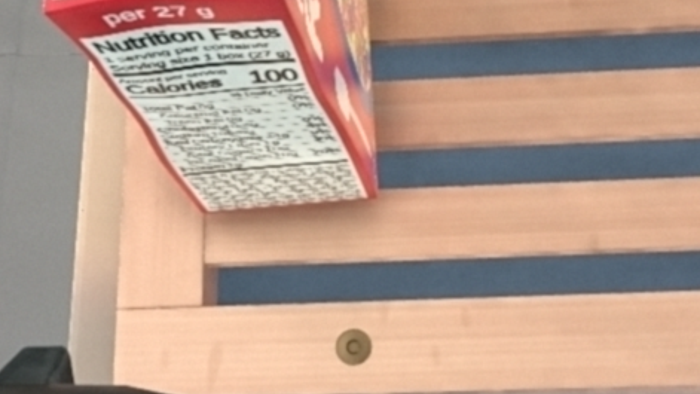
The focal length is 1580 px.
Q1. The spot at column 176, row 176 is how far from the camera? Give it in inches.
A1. Looking through the camera, the spot at column 176, row 176 is about 13.4 in away.

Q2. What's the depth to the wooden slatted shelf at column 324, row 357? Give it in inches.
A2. Looking through the camera, the wooden slatted shelf at column 324, row 357 is about 14.1 in away.

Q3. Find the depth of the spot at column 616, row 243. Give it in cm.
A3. In camera coordinates, the spot at column 616, row 243 has a depth of 35.5 cm.

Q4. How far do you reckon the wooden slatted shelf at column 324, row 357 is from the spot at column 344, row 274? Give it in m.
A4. The segment joining the wooden slatted shelf at column 324, row 357 and the spot at column 344, row 274 has a length of 0.180 m.

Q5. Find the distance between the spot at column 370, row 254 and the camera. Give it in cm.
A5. The distance between the lens and the spot at column 370, row 254 is 36.2 cm.

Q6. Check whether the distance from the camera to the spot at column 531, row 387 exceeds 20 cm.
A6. Yes.

